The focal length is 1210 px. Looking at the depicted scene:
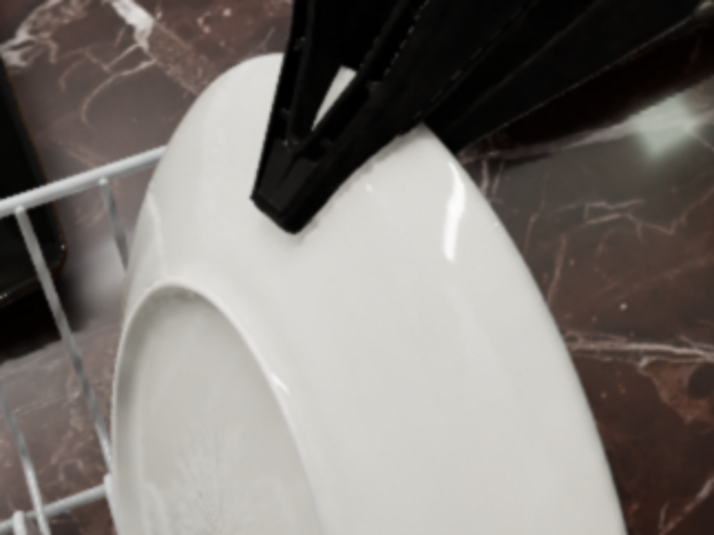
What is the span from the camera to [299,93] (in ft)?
0.723

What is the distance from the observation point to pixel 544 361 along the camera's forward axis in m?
0.185

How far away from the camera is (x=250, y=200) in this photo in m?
0.233

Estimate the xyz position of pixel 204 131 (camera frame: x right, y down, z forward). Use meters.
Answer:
(-0.033, -0.029, 0.259)

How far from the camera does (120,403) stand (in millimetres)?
293

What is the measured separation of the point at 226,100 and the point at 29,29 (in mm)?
299

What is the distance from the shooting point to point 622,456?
437 mm

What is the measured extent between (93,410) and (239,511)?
0.166 m

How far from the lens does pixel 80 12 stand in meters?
0.526

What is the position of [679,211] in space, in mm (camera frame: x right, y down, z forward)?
(125, -23, 488)

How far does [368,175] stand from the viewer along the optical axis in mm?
209

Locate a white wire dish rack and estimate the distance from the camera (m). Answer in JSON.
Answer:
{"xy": [49, 191], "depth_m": 0.345}

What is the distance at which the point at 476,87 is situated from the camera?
208mm
